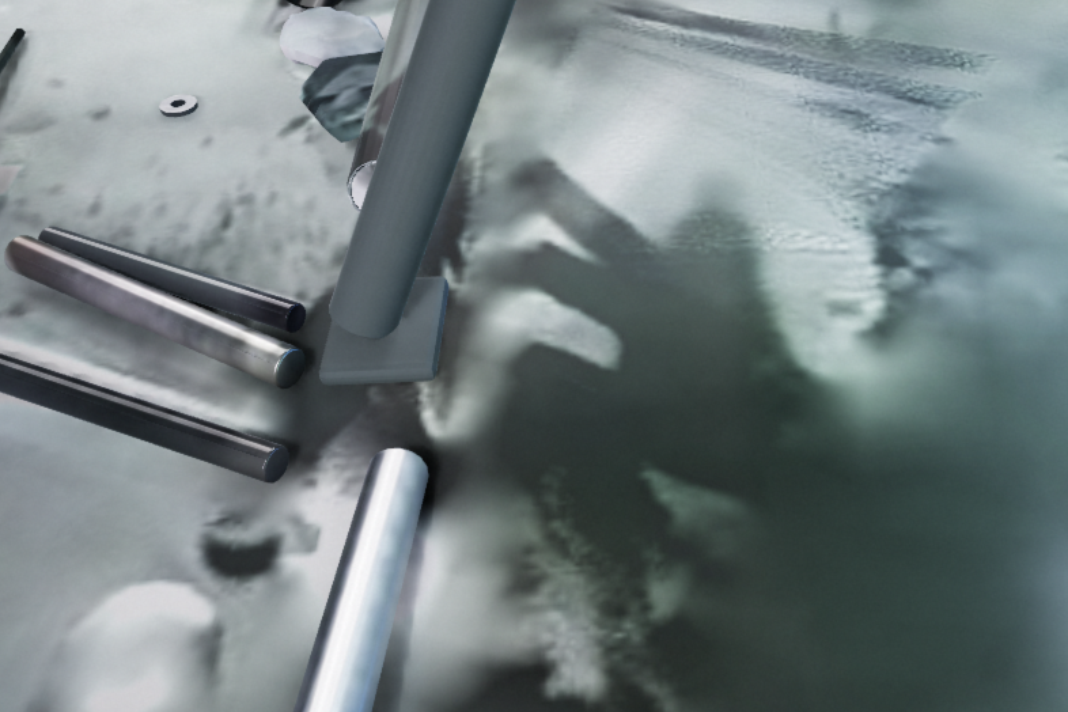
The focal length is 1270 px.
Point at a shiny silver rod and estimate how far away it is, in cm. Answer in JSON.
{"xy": [336, 659], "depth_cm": 25.4}
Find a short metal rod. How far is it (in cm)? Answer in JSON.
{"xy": [199, 326], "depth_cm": 35.3}
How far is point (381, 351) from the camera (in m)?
0.352
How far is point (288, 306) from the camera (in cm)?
36.2
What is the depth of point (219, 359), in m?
0.352
